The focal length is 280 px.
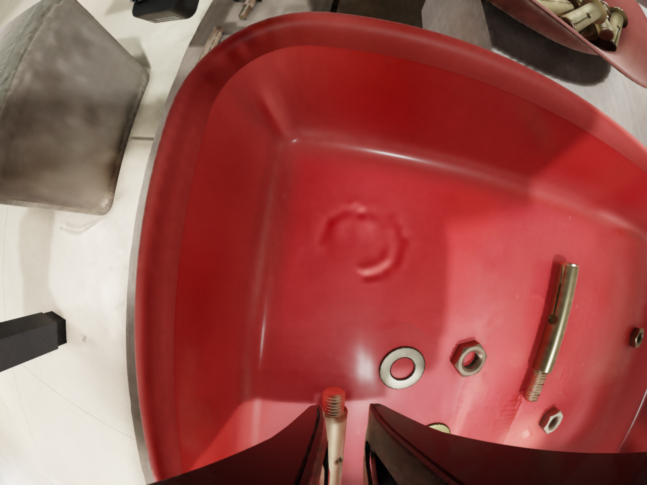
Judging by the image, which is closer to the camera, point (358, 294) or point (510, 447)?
point (510, 447)

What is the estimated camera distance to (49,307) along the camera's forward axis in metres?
0.271

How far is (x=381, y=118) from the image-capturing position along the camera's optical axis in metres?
0.076

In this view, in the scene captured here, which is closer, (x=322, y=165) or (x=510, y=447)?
(x=510, y=447)

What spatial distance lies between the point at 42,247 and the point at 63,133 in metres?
0.234

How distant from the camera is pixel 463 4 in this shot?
11.1cm

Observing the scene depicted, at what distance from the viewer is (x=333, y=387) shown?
0.086 m

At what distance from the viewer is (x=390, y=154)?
8.8cm

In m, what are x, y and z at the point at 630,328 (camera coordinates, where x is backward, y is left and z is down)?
(-0.089, -0.182, 0.051)

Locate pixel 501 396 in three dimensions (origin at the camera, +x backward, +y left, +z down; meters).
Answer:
(-0.088, -0.074, 0.064)

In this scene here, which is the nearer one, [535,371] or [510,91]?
[510,91]

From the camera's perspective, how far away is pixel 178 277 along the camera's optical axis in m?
0.053

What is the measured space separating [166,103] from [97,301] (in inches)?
10.20

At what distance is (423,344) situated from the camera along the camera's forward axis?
0.088m

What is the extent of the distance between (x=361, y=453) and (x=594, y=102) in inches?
8.42

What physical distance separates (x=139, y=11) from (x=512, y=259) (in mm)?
246

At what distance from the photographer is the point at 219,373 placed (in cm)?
7.1

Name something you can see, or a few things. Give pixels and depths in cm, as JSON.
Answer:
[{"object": "metal washer", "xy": [411, 354], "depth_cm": 8.7}, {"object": "nut", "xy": [553, 413], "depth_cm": 8.4}, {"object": "loose bolt", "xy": [554, 321], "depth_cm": 8.2}]
